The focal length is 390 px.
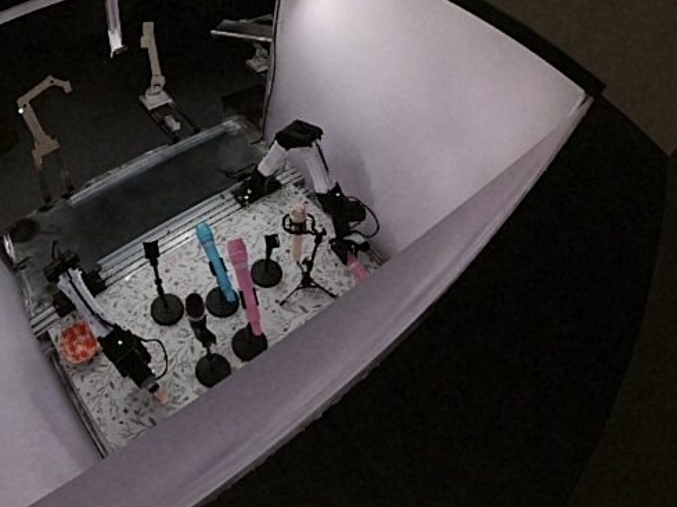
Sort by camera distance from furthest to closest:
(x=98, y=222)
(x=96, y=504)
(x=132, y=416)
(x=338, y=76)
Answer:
(x=98, y=222) > (x=338, y=76) > (x=132, y=416) > (x=96, y=504)

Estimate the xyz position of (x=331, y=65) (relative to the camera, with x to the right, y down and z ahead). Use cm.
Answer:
(-1.7, -62.2, 119.7)

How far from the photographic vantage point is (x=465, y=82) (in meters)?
0.90

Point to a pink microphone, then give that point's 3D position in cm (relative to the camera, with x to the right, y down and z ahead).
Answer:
[254, 312], at (-19.7, 13.8, 89.4)

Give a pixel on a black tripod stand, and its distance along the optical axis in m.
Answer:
[308, 284], 1.268 m

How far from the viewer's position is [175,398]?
1.03 meters

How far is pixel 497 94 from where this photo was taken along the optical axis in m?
0.85

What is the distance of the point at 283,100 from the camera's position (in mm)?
1474

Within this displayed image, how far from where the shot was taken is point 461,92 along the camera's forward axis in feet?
3.02

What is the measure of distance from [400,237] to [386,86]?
537mm

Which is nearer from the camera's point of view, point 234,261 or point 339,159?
point 234,261

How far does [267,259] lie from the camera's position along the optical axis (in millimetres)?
1248

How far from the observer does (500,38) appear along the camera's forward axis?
0.77 m

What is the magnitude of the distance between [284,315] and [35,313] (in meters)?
0.88

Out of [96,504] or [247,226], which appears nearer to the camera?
[96,504]

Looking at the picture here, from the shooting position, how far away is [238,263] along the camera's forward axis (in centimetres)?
88.5

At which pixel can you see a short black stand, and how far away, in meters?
[262,277], 1.304 meters

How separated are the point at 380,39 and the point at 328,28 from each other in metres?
0.21

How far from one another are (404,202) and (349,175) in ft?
0.83

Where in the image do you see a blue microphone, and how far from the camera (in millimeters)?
[202,236], 1043 millimeters

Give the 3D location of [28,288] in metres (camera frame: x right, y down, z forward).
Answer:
(-1.094, 0.126, 1.073)
